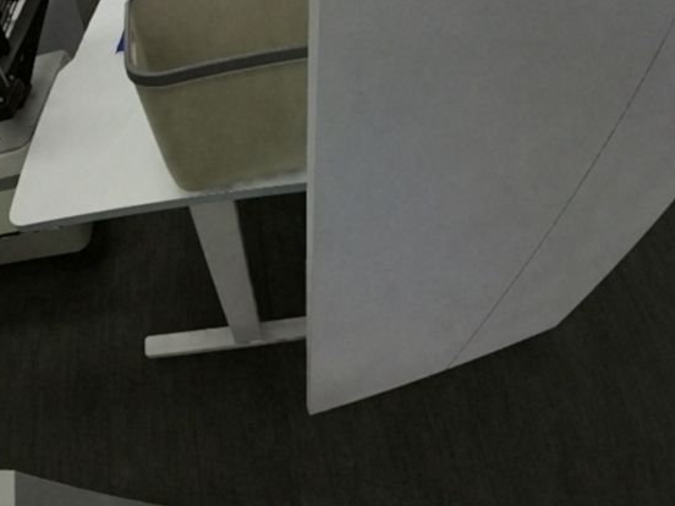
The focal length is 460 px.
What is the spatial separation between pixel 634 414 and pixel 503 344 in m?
0.534

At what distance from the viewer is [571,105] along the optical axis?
0.434 metres

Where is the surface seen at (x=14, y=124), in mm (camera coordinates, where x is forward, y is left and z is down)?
(935, 808, -334)

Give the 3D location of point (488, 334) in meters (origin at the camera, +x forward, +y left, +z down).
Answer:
(1.066, -0.366, 0.194)

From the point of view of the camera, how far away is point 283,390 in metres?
1.196

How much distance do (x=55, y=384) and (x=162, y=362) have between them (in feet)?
1.137

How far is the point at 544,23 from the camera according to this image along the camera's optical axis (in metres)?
0.330

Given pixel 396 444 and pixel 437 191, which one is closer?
pixel 437 191

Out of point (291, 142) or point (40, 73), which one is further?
point (40, 73)

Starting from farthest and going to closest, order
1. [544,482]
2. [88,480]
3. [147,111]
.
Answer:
[544,482] > [88,480] > [147,111]

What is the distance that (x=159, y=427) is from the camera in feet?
3.645

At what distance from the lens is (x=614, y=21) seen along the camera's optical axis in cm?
34.5

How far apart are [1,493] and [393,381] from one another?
2.978ft

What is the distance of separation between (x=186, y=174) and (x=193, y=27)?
0.792ft

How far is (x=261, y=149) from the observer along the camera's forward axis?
56.1 cm

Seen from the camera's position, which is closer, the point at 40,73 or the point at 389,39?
the point at 389,39

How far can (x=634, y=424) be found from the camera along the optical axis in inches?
46.00

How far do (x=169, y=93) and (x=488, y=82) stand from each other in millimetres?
310

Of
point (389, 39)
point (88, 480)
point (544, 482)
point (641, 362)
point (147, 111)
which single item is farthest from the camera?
point (641, 362)

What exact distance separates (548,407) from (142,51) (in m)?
1.310

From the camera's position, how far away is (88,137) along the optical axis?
65.3 centimetres

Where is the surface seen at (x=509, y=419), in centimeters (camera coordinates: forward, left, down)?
(117.7, -48.5, 46.3)

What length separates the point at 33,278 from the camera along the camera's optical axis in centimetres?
133.0
